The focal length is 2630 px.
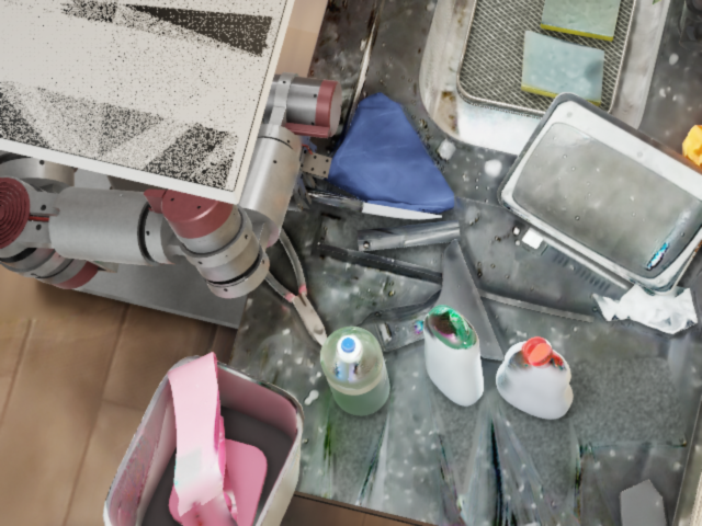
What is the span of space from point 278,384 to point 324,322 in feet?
0.329

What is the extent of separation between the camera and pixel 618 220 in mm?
3402

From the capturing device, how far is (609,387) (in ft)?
11.050

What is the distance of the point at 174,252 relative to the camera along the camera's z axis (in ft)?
9.525

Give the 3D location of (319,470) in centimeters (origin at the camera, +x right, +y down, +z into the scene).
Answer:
(-4.0, 26.6, 335.7)

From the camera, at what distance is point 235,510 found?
3177 millimetres

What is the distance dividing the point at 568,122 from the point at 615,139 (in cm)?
6.6

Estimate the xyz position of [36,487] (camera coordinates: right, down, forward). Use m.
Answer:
(-0.517, 0.369, 4.318)

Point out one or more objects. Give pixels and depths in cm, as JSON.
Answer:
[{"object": "white bottle", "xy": [527, 390], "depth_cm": 324.5}, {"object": "dark handled pliers", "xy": [298, 301], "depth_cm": 340.3}, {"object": "black handled knife", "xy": [332, 197], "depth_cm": 342.1}]

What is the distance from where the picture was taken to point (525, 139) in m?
3.673

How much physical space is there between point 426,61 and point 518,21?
0.218m

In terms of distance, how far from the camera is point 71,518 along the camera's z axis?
4301mm

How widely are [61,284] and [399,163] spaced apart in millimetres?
544

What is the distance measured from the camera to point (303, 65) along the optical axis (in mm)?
4490

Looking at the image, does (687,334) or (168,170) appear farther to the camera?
(687,334)

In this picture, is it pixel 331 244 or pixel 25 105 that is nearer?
pixel 25 105

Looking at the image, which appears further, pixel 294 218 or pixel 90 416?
pixel 90 416

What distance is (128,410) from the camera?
14.255ft
